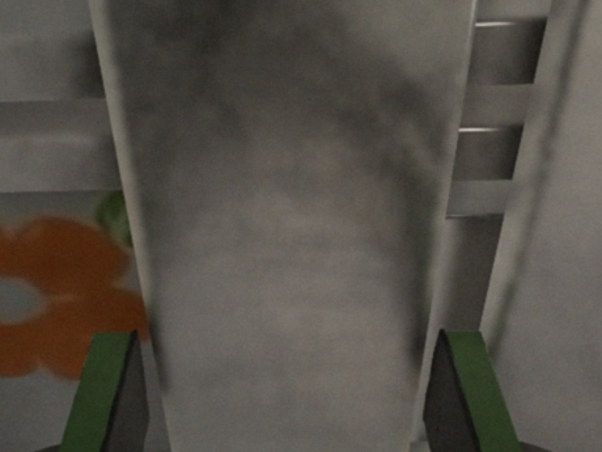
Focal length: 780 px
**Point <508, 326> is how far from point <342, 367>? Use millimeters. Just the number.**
34

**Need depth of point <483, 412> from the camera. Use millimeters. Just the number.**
137

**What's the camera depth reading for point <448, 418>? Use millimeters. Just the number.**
146

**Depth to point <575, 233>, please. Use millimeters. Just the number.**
139

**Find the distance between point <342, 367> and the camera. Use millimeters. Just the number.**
160

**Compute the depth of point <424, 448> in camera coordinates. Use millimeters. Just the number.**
245

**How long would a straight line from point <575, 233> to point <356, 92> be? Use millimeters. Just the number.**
51

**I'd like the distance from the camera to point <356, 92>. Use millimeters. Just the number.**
117

